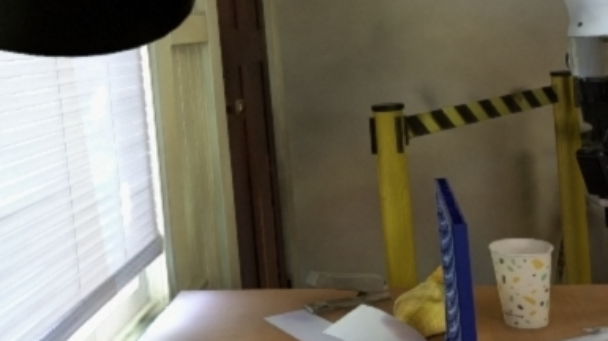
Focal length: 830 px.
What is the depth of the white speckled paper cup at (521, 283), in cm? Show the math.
True size ≈ 13.1 cm
Edges: (521, 238), (521, 327)
Apparent size = 327 - 238 = 89 px
Depth = focal length × true size / apparent size = 830 × 13.1 / 89 = 122.2 cm
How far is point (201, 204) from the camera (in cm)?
186.4
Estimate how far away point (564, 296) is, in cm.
129.3
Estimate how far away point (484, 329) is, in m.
1.19
